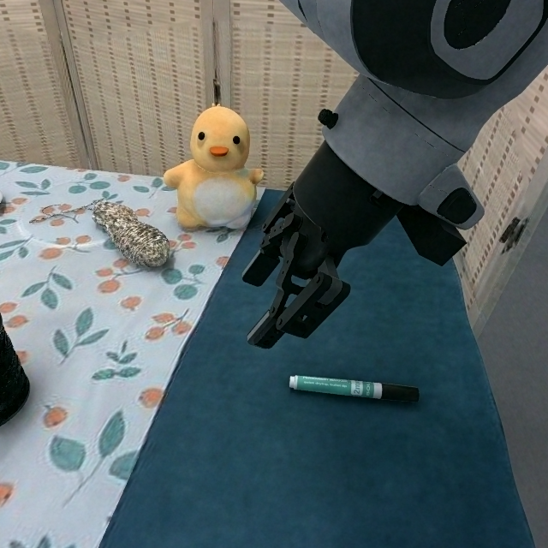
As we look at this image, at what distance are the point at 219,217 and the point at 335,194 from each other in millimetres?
407

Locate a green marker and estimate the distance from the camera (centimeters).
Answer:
(306, 385), 46.8 centimeters

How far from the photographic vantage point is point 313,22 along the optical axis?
0.694ft

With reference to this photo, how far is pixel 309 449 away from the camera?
0.425 meters

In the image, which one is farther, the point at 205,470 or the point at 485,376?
the point at 485,376

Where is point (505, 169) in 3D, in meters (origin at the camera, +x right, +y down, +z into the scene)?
(0.345, -0.155, 0.647)

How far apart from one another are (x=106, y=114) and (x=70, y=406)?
983 millimetres

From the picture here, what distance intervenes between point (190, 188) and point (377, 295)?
0.320m

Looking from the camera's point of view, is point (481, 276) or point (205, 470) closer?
point (205, 470)

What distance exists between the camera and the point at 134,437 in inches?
16.78

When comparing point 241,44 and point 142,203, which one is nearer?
point 142,203

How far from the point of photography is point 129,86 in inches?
43.34

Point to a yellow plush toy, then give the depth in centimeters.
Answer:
(229,188), 65.9 centimeters

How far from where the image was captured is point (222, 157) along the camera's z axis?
63.8cm

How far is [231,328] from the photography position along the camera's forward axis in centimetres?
54.3

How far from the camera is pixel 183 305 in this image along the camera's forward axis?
1.870 ft

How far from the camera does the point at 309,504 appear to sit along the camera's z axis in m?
0.386

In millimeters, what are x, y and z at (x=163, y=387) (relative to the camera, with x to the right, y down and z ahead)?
(-119, 123, 472)

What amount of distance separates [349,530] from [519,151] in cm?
53.8
